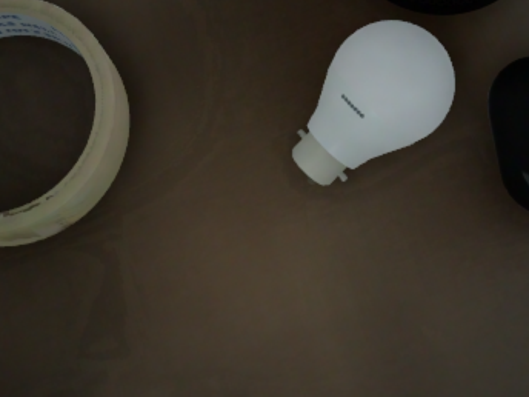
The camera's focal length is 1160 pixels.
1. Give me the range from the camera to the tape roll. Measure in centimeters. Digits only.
42
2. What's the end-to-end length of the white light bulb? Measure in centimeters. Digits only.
6
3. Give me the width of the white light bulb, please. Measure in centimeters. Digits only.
4
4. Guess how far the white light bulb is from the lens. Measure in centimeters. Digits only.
40
